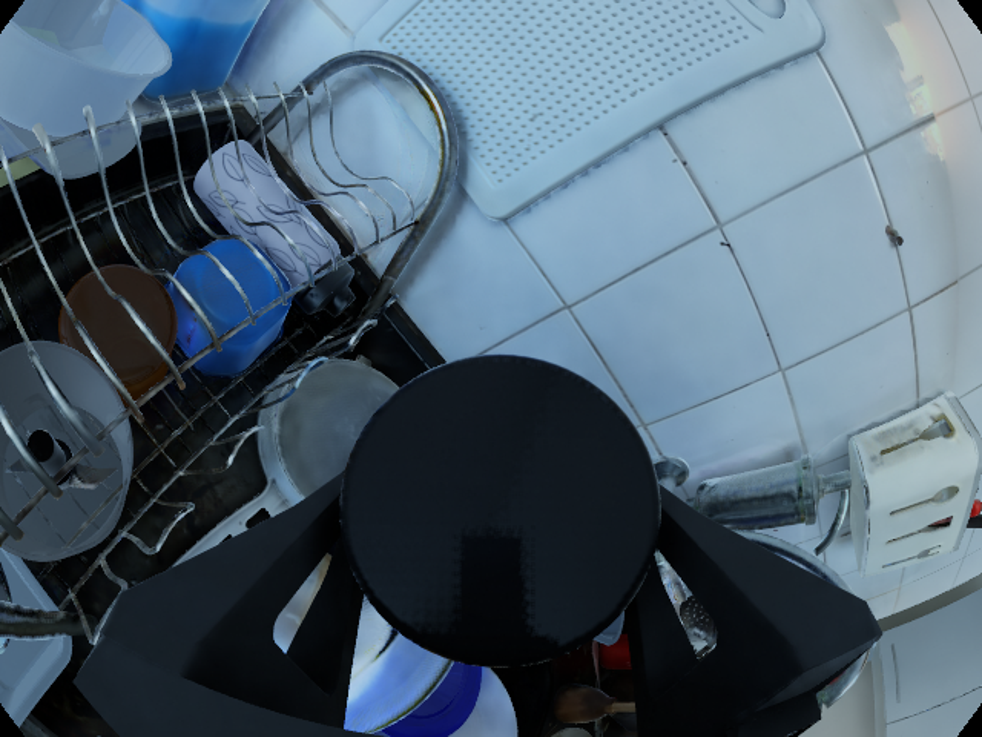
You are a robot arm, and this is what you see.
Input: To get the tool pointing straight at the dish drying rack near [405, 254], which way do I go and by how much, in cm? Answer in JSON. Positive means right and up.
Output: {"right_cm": -7.8, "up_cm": 0.3}
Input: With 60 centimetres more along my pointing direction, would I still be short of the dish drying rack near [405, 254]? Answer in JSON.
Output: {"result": false}
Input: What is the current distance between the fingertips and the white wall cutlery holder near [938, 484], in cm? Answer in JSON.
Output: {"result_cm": 42.1}
